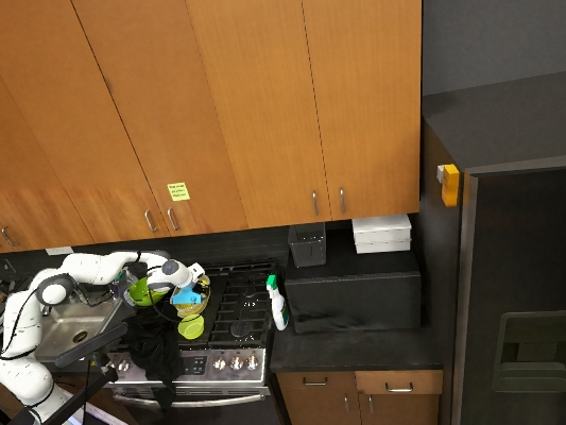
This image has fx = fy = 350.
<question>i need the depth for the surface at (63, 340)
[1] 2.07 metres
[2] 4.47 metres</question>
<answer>1</answer>
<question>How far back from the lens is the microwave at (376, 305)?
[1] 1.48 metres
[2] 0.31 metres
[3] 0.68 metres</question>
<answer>1</answer>
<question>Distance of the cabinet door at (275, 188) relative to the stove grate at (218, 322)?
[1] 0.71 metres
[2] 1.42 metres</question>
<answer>1</answer>
